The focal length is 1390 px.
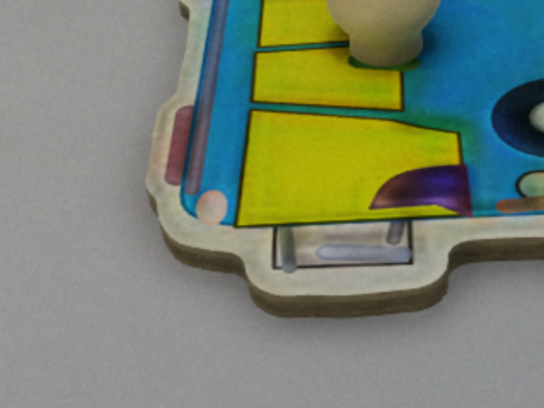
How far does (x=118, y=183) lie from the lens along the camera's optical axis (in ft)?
0.49

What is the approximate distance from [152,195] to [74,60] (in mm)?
33

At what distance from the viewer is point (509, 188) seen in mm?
139

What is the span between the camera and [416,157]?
14.5 cm

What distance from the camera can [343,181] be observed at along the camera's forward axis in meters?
0.14

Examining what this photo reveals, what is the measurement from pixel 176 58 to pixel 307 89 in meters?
0.02

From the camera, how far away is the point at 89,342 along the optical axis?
0.13m

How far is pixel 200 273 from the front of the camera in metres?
0.14

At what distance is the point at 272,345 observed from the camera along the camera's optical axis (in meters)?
0.13

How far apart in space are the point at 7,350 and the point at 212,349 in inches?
0.77

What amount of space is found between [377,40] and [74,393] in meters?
0.05

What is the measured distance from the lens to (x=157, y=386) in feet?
0.42

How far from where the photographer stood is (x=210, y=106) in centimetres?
15.6

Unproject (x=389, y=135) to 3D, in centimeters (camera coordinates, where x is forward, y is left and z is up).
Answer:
(14.8, -1.3, 0.7)

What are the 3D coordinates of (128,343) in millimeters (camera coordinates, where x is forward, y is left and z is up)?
(132, 13, -13)

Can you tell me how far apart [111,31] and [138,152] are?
0.03 meters

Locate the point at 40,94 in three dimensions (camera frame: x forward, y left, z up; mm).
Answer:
(165, 27, 13)
